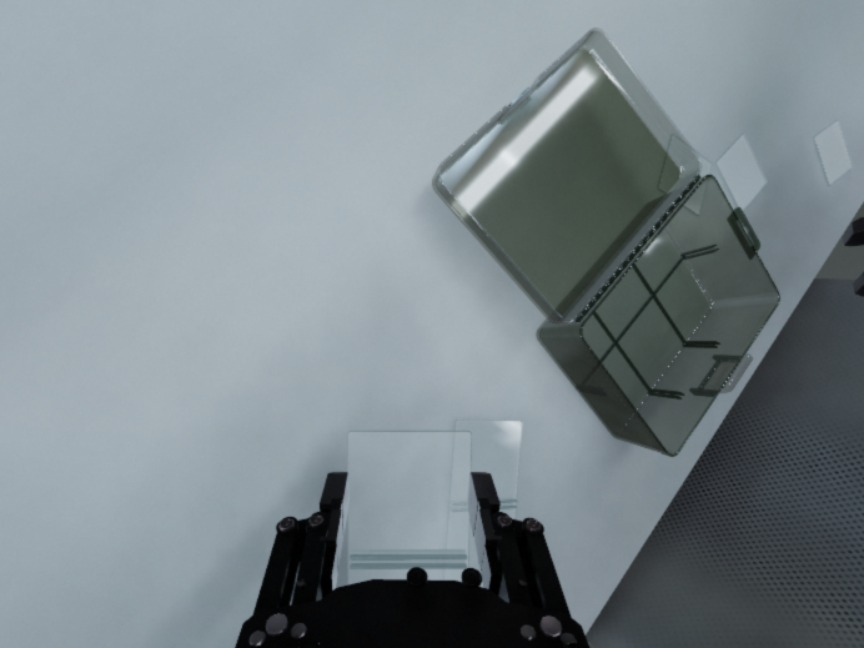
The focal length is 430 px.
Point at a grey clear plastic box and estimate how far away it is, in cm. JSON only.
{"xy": [641, 324], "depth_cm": 33.3}
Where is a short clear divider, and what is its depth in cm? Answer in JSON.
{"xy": [823, 141], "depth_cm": 42.1}
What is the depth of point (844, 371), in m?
0.390
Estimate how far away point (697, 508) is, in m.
0.377
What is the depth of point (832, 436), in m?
0.370
